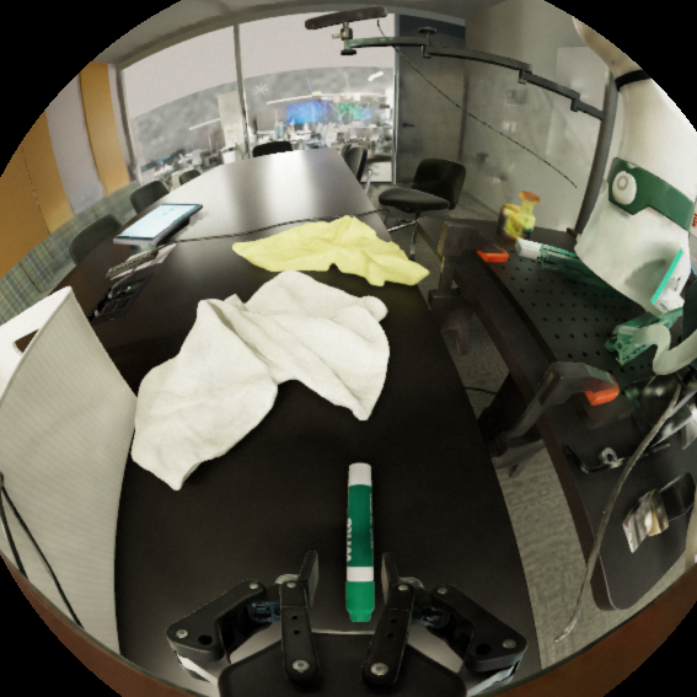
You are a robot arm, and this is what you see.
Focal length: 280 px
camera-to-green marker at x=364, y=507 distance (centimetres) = 18
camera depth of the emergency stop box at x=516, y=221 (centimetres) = 38
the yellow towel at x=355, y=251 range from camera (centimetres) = 42
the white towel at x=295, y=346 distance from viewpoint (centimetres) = 29
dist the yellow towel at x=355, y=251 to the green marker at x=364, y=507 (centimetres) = 35
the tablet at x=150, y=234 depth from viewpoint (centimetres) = 62
